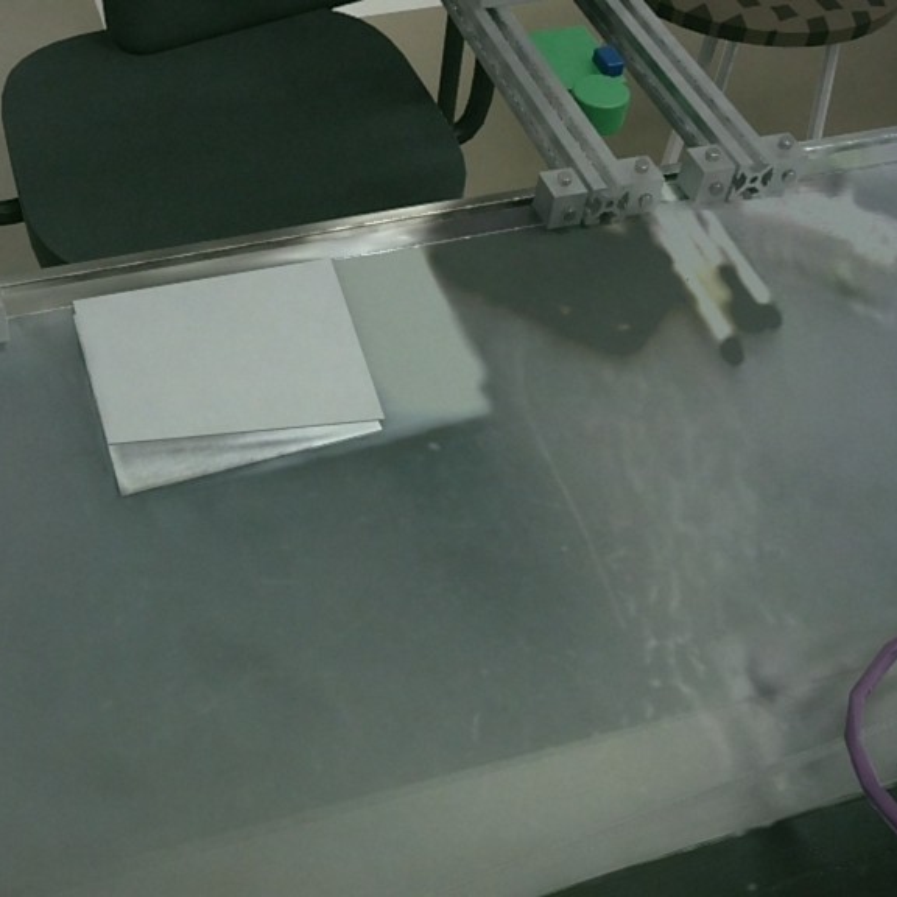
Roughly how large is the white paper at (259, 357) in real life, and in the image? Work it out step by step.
Actual size ≈ 16.2 cm
Opposite edges: (96, 400), (356, 333)
Size in pixels = √((356 - 96)² + (400 - 333)²) = 268 px
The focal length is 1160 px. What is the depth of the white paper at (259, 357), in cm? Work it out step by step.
Distance = focal length × actual size / size in pixels = 1160 × 16.2 / 268 = 70.1 cm
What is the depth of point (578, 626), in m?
0.58
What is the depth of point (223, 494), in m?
0.63
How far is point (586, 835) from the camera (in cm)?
51.1
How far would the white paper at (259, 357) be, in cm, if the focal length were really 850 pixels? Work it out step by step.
Distance = focal length × actual size / size in pixels = 850 × 16.2 / 268 = 51.4 cm
